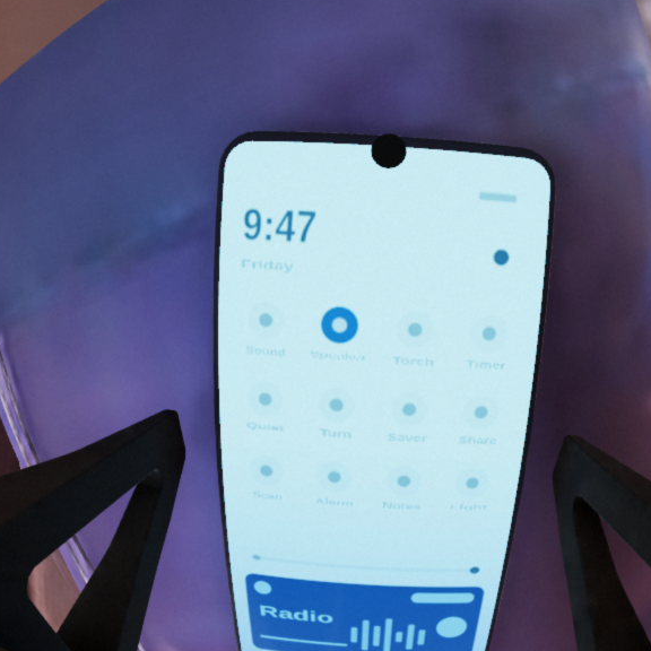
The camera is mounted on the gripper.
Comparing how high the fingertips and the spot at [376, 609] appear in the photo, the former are higher.
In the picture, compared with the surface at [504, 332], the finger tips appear lower.
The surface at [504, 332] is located 4.0 centimetres from the end effector's fingertips.
